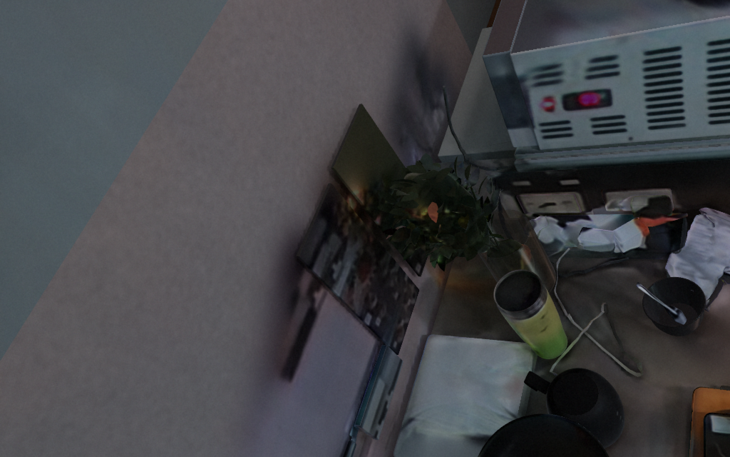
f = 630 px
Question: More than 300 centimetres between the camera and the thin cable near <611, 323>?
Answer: nope

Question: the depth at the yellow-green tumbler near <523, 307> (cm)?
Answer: 107.0 centimetres

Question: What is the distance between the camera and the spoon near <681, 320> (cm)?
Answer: 111.1 centimetres

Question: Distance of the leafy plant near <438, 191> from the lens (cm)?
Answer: 108.0 centimetres

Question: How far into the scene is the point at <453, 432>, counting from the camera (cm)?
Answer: 117.9 centimetres

